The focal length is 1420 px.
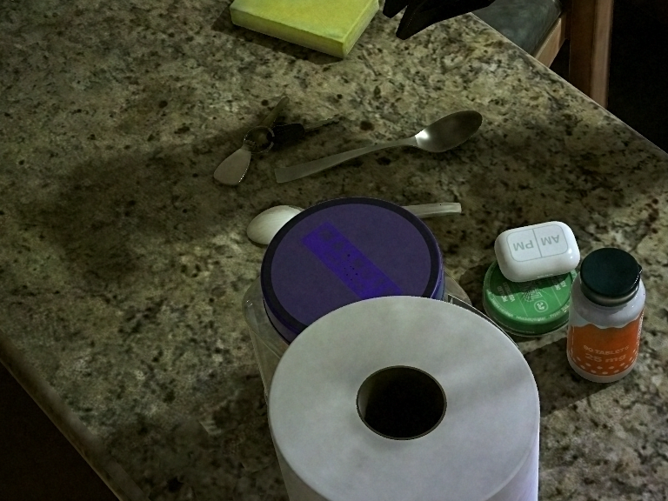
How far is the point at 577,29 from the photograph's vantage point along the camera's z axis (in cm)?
179.5

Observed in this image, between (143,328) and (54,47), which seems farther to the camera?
(54,47)

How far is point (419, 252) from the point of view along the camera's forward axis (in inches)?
34.79

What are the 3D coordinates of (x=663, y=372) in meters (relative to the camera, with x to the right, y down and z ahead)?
(0.236, 0.087, 1.014)

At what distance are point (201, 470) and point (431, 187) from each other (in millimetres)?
299

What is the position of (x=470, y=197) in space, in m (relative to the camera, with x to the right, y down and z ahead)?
(0.108, -0.042, 1.125)

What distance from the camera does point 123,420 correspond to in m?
1.034

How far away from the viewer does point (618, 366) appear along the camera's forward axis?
99.6 centimetres

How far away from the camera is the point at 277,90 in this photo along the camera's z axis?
1214mm

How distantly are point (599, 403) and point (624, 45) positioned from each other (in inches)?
63.72

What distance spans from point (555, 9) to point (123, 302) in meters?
0.861

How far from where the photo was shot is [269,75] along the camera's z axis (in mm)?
1225

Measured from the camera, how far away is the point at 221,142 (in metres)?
1.185

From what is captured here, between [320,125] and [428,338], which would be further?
[320,125]

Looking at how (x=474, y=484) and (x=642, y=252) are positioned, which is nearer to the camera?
(x=474, y=484)

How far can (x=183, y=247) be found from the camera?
3.685 feet

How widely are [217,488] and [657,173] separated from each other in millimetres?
426
